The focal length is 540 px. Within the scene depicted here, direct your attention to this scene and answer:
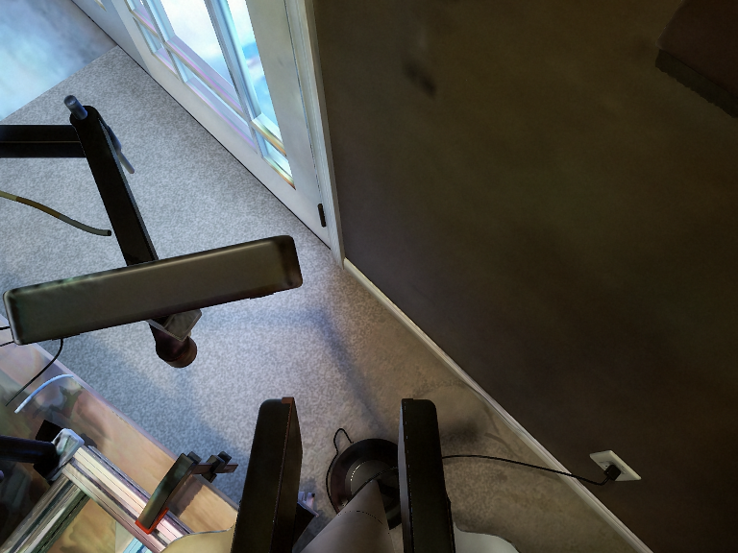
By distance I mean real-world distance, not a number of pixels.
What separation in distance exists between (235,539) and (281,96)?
41.98 inches

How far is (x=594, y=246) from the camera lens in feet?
2.09

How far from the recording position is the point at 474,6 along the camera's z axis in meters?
0.52

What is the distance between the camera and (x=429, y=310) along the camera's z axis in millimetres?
1289

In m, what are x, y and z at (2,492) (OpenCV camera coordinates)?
(-0.492, 0.290, 0.726)

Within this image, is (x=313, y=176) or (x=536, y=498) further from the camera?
(x=536, y=498)

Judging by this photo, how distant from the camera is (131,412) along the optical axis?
1.45m

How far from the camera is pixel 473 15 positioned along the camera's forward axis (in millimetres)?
533

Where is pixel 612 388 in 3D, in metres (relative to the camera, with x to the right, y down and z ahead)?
(0.382, 0.176, 0.849)

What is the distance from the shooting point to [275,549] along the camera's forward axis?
89mm

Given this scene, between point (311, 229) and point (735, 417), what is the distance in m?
1.18

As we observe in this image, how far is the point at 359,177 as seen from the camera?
104.5 cm

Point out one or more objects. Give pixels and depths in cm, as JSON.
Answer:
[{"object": "patio door", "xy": [116, 24], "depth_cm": 170.8}, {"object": "socket", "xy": [598, 458], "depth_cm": 109.0}]

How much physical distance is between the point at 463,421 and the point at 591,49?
3.710ft

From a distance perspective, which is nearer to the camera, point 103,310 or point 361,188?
point 103,310

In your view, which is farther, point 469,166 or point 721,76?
point 469,166

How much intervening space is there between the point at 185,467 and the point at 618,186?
58.8cm

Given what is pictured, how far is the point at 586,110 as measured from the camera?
0.51 metres
